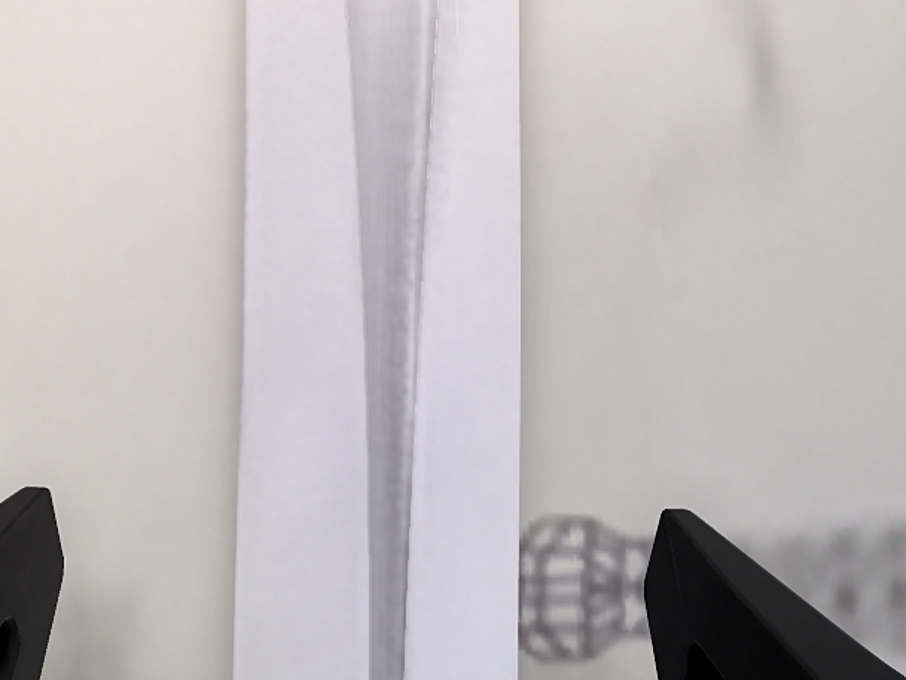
Prompt: What's the approach distance from the fingertips to point 262,423? (Unit: m) Leave out the unit.
Response: 0.037

Prompt: Could you tell me how far to the left or right point 305,301 is from the fingers? (Unit: m) Leave out the unit. Count left as positive.
Response: +0.009

Prompt: How far forward must the end effector still travel before its fingertips come level with point 305,301? (Unit: m) Leave out the unit.
Response: 0.046

Prompt: Relative to the gripper, is point 262,423 on the left? Yes or no?
Response: yes

Prompt: What's the vertical misalignment between the gripper heading and point 305,301, seen in the wrist cam? (Unit: m) Leave out the unit. Positive means down.
Response: -0.005

